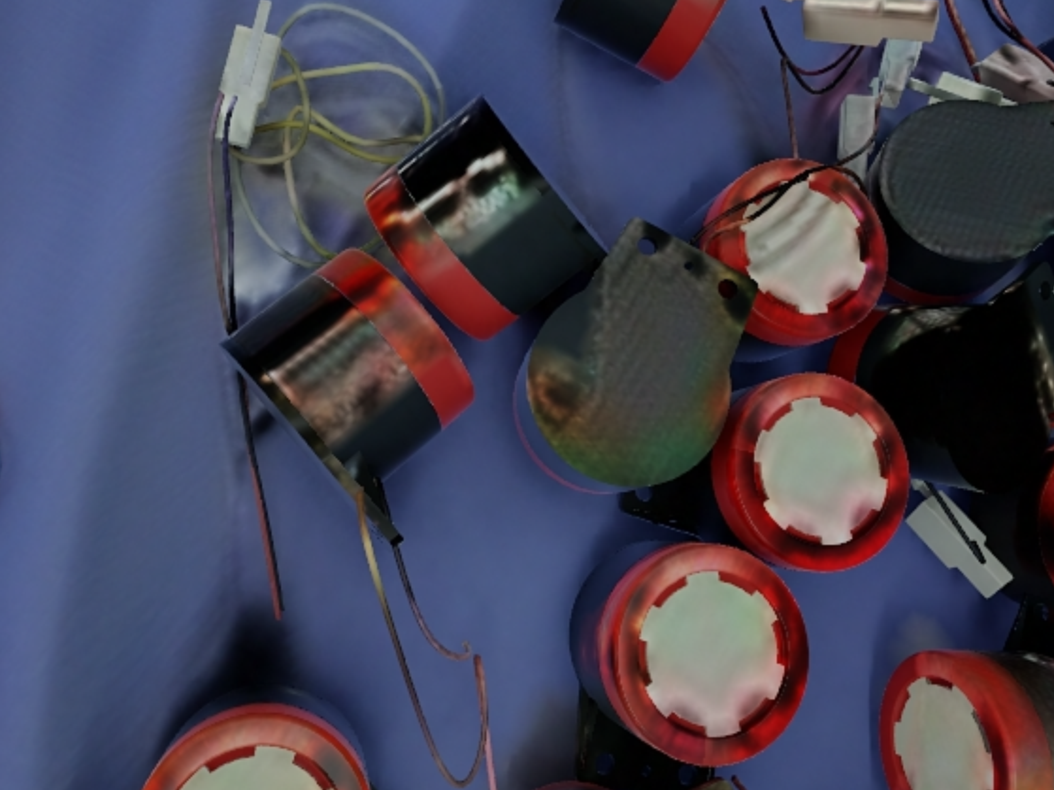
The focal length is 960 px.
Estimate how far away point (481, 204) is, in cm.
23.2
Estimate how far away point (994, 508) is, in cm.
28.6
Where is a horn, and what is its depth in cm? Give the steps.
Pixel: (336, 404)
Endpoints: (302, 450), (442, 333)
Size in the image = √((442 - 302)² + (450 - 333)²) = 182 px
Actual size ≈ 4.5 cm
Depth = focal length · actual size / size in the image = 960 · 4.5 / 182 = 23.7 cm
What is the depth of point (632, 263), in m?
0.253
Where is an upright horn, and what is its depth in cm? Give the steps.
Pixel: (677, 685)
Endpoints: (575, 669), (808, 669)
Size in the image = 808 - 575 = 233 px
Actual size ≈ 6.1 cm
Depth = focal length · actual size / size in the image = 960 · 6.1 / 233 = 25.1 cm
